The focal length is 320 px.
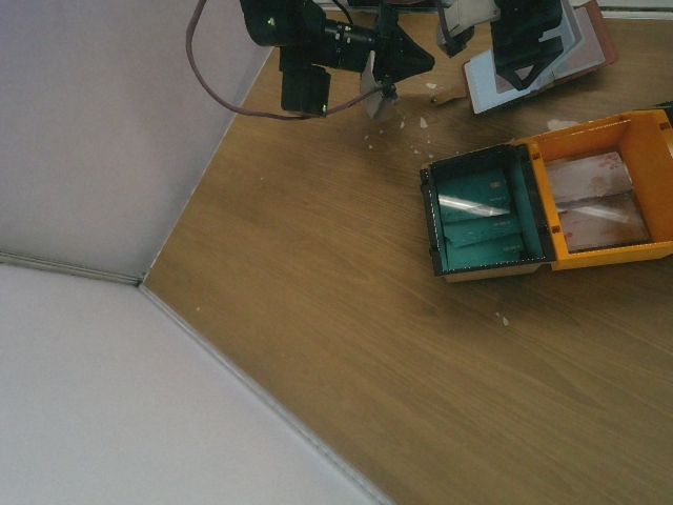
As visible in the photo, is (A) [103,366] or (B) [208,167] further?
(B) [208,167]

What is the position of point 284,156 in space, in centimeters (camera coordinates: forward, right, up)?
(61.6, -10.2, 18.8)

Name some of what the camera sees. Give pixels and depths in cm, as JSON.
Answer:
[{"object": "green credit card", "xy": [477, 189], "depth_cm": 43.3}, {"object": "white credit card", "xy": [612, 174], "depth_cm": 37.4}, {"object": "yellow bin", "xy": [652, 198], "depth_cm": 34.0}, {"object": "black bin", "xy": [525, 204], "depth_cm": 36.7}]

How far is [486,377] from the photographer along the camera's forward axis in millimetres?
385

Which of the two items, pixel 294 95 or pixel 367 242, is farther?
pixel 367 242

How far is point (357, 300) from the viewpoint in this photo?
0.478m

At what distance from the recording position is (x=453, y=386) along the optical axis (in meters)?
0.397

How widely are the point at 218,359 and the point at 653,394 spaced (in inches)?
23.35

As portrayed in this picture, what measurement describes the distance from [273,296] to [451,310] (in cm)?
28.7

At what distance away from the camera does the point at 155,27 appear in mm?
580

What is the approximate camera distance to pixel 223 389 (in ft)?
1.574

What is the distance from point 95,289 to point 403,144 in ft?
2.020

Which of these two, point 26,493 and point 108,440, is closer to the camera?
point 26,493

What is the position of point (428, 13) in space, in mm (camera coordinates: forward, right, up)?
(568, 165, 430)

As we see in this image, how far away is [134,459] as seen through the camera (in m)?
0.289

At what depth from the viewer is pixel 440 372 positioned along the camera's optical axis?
0.407 meters

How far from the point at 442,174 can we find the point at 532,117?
0.493 feet

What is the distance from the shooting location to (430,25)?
0.557m
